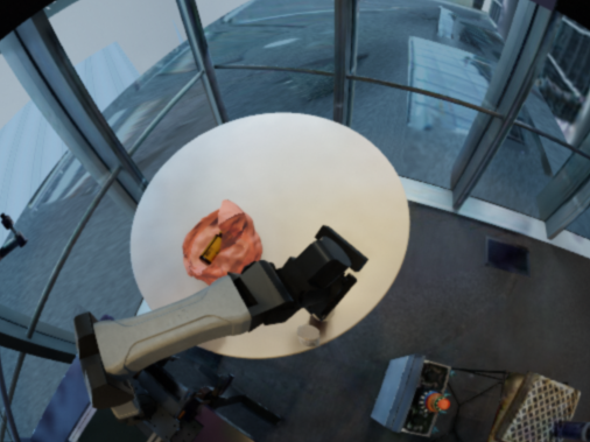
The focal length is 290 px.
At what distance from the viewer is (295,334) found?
647 mm

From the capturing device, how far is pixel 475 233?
188.2 cm

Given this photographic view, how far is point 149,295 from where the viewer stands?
727 millimetres

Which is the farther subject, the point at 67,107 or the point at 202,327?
the point at 67,107

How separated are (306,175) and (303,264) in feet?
1.874

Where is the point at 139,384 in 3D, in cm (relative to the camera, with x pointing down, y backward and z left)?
(40.7, -55.9, 39.0)

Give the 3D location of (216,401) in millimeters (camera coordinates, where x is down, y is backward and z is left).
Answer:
(461, -609, 201)

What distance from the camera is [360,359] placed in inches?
59.96

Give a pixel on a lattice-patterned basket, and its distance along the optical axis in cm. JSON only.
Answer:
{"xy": [542, 419], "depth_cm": 60.1}

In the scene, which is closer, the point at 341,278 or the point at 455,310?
the point at 341,278

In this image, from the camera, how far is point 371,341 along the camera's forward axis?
5.170ft

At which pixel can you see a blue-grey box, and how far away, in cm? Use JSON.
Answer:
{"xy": [402, 398], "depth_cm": 100.1}

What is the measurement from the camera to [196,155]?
1.011 meters

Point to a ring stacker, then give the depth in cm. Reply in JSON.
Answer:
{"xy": [428, 401], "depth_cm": 98.0}

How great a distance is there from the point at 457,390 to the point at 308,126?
1715mm

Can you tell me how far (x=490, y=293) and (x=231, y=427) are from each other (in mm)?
1879

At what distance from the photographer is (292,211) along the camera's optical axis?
836mm

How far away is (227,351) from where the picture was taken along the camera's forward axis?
634mm

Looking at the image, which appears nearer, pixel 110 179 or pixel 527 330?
pixel 110 179

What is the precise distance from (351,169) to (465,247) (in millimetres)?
1461
